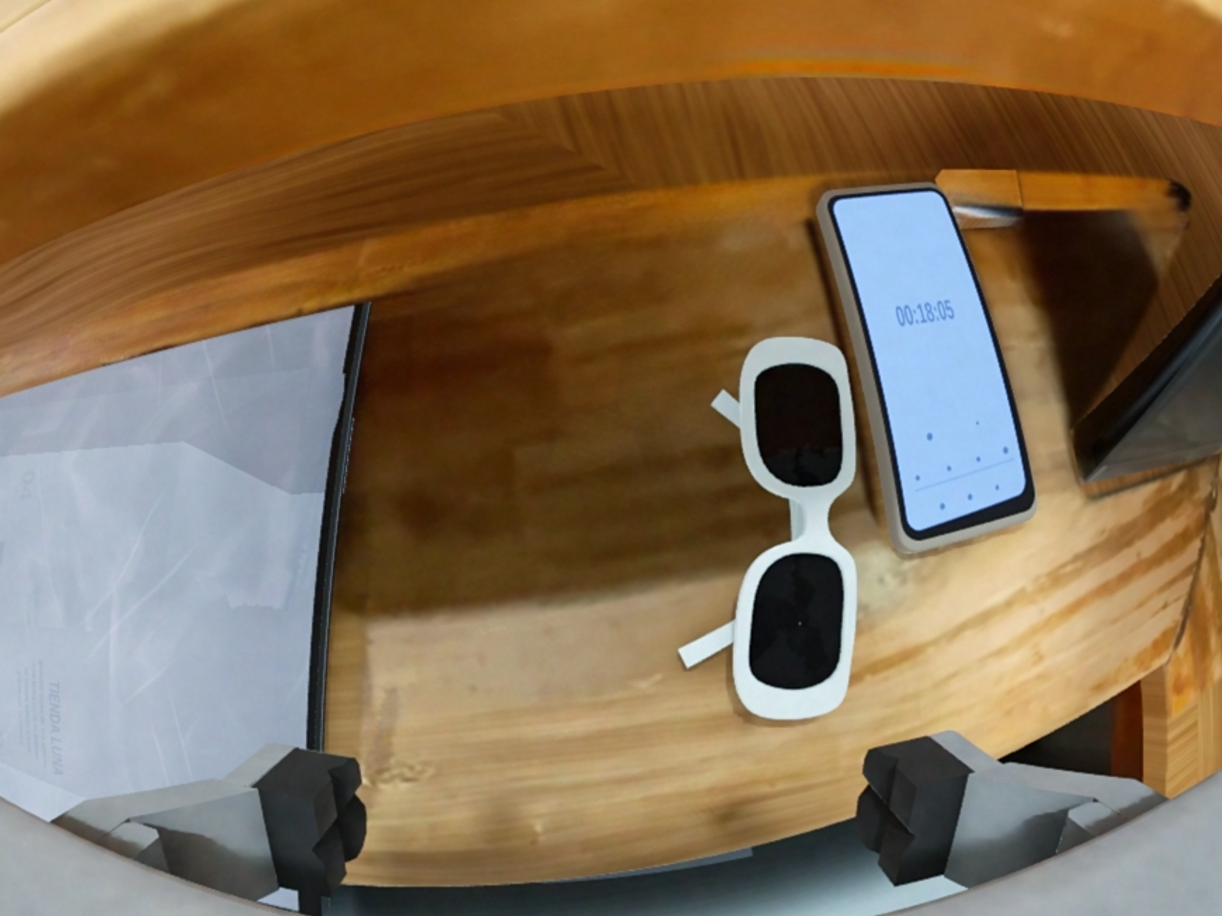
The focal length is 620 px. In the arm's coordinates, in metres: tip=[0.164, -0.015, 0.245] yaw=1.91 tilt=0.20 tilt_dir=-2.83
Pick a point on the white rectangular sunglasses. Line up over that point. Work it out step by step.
White rectangular sunglasses: pixel (811, 408)
Going straight down, the gripper lands at: (599, 667)
Offset right in the image ≈ 0.088 m
Offset up in the image ≈ 0.103 m
Image right, in the arm's axes = (cos(yaw), sin(yaw)) = (cos(1.91), sin(1.91)) = (-0.333, 0.943)
Image up, in the arm's axes = (-sin(yaw), cos(yaw)) = (-0.943, -0.333)
Move = offset right × image right + offset up × image up = 0.088 × (-0.333, 0.943) + 0.103 × (-0.943, -0.333) = (-0.126, 0.049) m
Target = tip + move = (0.164, -0.015) + (-0.126, 0.049) = (0.038, 0.034) m
Length of the move = √((-0.126)² + 0.049²) = 0.135 m
Already lined up (within 0.02 m)? 0.135 ≥ 0.02, so no
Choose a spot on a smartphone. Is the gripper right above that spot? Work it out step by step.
Smartphone: pixel (899, 257)
Going straight down, the gripper lands at: (599, 667)
Offset right in the image ≈ 0.160 m
Offset up in the image ≈ 0.188 m
Image right, in the arm's axes = (cos(yaw), sin(yaw)) = (cos(1.91), sin(1.91)) = (-0.333, 0.943)
Image up, in the arm's axes = (-sin(yaw), cos(yaw)) = (-0.943, -0.333)
Move = offset right × image right + offset up × image up = 0.160 × (-0.333, 0.943) + 0.188 × (-0.943, -0.333) = (-0.231, 0.088) m
Target = tip + move = (0.164, -0.015) + (-0.231, 0.088) = (-0.067, 0.073) m
Length of the move = √((-0.231)² + 0.088²) = 0.247 m
Lined up (within 0.02 m)? 0.247 ≥ 0.02, so no
